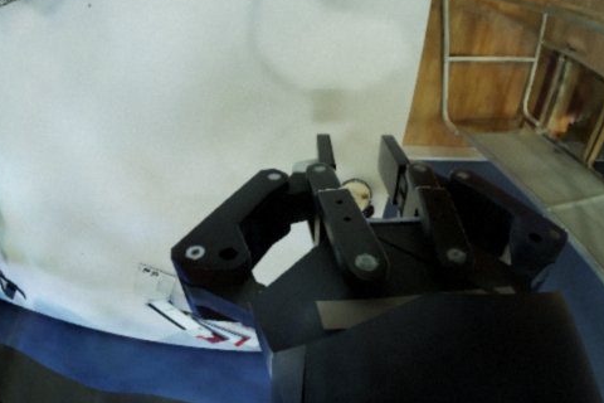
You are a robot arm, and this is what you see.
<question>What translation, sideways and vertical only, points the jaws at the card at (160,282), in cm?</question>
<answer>22.2 left, then 23.0 down</answer>
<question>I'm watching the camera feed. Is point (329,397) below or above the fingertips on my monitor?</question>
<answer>Below</answer>
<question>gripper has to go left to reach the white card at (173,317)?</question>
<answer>Yes</answer>
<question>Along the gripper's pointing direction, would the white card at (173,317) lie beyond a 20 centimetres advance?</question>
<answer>No</answer>
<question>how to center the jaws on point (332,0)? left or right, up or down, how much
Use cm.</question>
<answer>0.7 left, then 8.5 up</answer>
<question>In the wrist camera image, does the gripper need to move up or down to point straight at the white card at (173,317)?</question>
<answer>down</answer>
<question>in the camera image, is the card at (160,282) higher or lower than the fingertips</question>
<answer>Lower</answer>
